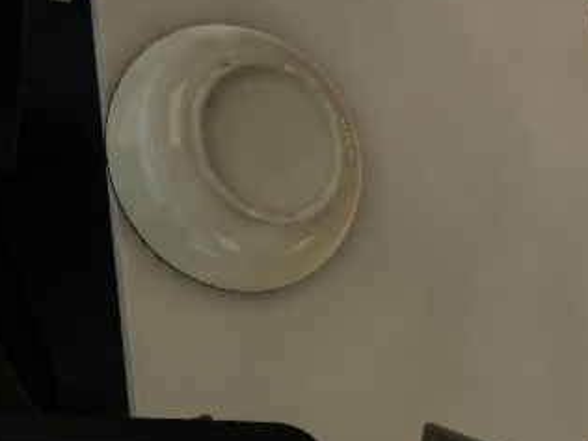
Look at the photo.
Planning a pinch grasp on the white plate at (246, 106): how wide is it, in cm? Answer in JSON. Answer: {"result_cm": 16.2}
